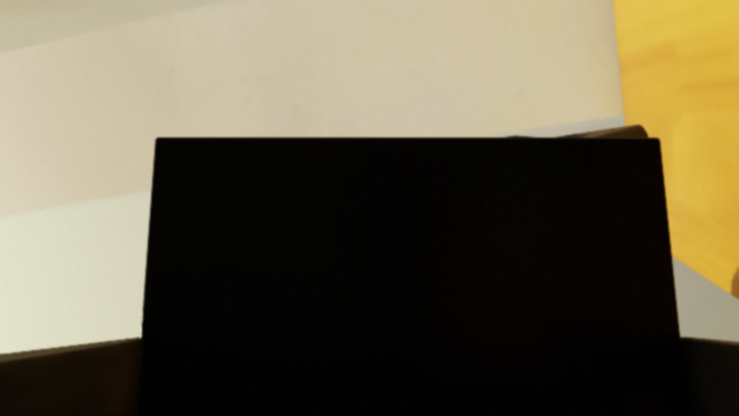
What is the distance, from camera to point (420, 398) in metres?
0.08

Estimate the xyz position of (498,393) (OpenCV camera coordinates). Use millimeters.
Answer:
(18, 26, 76)

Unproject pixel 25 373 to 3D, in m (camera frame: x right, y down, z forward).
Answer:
(-0.034, 0.016, 0.052)

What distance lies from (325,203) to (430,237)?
1.7 centimetres

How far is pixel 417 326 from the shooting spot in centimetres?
7.7

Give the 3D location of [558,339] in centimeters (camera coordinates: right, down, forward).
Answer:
(2.7, 1.9, 7.7)

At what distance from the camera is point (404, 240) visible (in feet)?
0.26

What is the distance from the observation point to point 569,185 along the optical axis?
81 mm

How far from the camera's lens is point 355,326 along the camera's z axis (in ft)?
0.25

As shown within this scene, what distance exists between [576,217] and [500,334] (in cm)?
2.1

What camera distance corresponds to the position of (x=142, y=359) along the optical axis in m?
0.08

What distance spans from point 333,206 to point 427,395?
0.03 meters

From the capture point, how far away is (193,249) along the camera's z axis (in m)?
0.08

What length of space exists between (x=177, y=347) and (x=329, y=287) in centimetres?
2.4

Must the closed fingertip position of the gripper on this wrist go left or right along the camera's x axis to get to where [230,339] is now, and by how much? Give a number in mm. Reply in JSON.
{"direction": "left", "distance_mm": 27}

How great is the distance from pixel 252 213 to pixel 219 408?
0.03 metres

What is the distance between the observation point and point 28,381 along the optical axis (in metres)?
0.05

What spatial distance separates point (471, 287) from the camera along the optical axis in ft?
0.26

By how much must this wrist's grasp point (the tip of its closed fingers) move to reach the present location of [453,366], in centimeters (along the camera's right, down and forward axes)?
(0.6, -0.4, -0.7)

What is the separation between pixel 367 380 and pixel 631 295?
4.1cm

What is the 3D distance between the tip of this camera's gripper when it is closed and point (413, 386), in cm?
0.8
